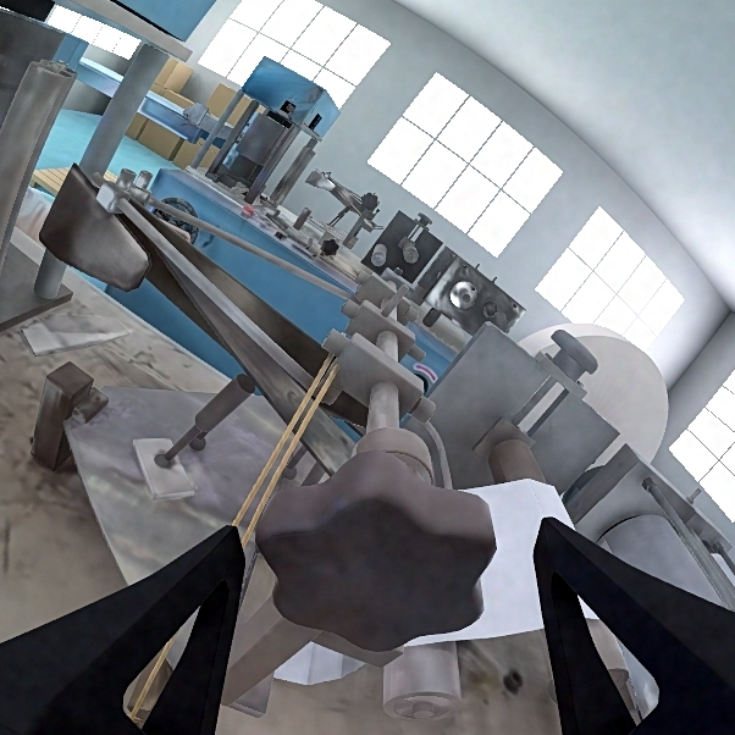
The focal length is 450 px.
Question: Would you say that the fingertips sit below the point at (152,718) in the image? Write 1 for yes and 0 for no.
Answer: 0

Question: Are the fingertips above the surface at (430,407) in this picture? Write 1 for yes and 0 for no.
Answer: 0

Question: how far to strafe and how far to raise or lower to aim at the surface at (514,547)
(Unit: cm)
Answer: right: 10 centimeters, then down: 17 centimeters

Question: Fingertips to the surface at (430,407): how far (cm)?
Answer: about 11 centimeters

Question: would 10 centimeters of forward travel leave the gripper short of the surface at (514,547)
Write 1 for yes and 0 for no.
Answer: 1

